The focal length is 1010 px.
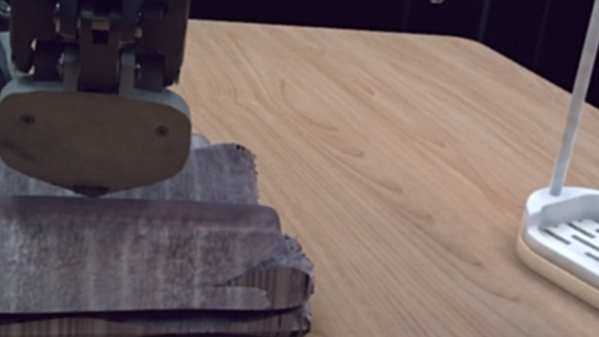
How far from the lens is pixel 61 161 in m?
0.32

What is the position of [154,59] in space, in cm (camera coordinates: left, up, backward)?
(4.4, 3.3, -31.3)

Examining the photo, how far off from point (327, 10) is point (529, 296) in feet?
4.55

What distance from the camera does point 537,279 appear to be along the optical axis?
442mm

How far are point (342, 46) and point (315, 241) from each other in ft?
1.22

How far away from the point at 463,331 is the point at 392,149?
0.20 m

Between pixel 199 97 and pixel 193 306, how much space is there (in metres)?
0.29

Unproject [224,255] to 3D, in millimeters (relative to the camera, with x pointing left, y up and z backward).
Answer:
(26, -30, -348)

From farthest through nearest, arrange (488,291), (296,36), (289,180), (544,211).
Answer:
(296,36), (289,180), (544,211), (488,291)

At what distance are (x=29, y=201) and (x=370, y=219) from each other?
0.628 feet

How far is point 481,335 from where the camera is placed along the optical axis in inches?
15.25

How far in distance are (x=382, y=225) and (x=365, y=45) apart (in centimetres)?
35.9

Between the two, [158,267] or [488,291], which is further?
[488,291]

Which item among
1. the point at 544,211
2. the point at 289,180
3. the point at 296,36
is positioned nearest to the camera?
the point at 544,211

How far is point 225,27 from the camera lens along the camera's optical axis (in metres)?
0.79

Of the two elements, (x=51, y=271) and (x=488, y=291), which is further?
(x=488, y=291)

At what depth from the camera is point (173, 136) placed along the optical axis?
31.8 cm

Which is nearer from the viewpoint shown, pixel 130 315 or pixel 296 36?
pixel 130 315

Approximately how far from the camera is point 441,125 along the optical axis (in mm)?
639

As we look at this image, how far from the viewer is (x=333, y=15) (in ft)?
5.87

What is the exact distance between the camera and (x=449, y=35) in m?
1.83

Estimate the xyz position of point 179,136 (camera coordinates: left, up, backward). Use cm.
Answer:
(3.7, 1.0, -31.8)

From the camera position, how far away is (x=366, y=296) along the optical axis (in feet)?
1.33
